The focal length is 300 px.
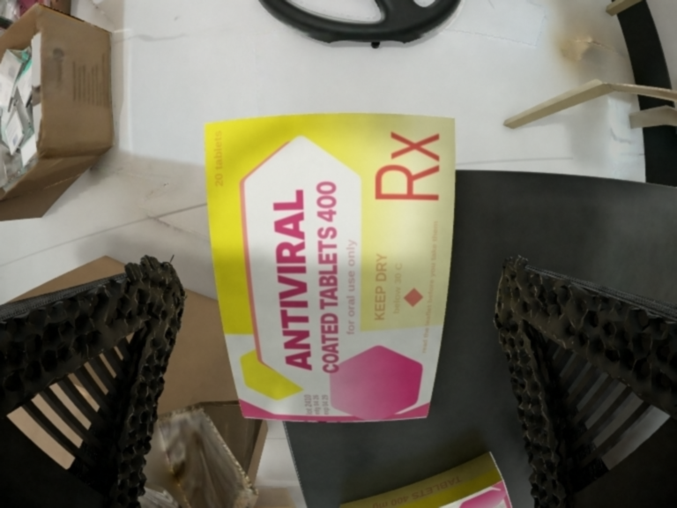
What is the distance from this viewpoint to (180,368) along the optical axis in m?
0.368

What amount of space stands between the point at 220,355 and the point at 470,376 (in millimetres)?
413

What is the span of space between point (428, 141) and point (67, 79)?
0.633 meters

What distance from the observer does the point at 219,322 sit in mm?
514

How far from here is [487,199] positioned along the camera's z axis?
0.106 m

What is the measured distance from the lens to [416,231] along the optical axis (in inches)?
3.30

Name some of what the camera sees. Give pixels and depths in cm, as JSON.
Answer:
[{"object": "brown cardboard box", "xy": [89, 128], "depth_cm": 40.7}, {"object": "beige chair", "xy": [574, 100], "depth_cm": 31.7}]

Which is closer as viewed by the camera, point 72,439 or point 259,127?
point 259,127

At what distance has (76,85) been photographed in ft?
1.155

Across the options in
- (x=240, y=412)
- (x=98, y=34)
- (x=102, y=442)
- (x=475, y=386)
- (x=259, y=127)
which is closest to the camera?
(x=102, y=442)

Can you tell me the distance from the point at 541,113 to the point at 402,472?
0.534m

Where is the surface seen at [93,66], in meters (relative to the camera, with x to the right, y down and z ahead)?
(-0.500, -0.382, 0.391)

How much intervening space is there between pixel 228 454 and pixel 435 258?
23.8 centimetres

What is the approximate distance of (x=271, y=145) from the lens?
7.8cm

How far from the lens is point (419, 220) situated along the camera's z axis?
3.27 inches

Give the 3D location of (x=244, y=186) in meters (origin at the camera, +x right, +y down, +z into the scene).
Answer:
(-0.026, -0.019, 0.081)

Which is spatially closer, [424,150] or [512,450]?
[424,150]

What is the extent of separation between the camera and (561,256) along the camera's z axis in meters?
0.111
